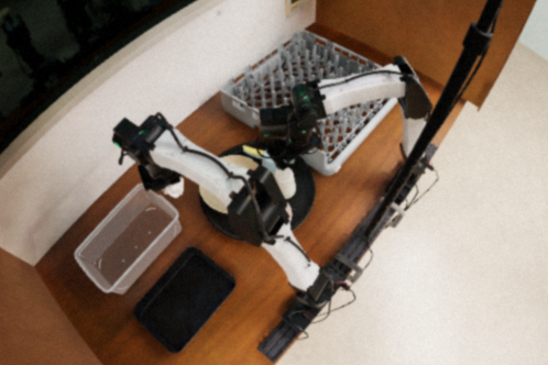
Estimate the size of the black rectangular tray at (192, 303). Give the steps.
Real size ≈ 27.4 cm
Edge pixels: (153, 335), (216, 262)
Size in pixels = √((216 - 153)² + (335 - 262)²) = 96 px
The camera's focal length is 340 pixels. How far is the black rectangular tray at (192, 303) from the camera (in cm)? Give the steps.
Distance = focal length × real size / size in pixels = 340 × 27.4 / 96 = 97.0 cm
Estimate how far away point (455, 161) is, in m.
1.914
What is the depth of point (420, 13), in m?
1.035
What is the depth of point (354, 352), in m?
1.520
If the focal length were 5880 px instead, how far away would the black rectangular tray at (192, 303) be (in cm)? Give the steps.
Distance = focal length × real size / size in pixels = 5880 × 27.4 / 96 = 1678.2 cm
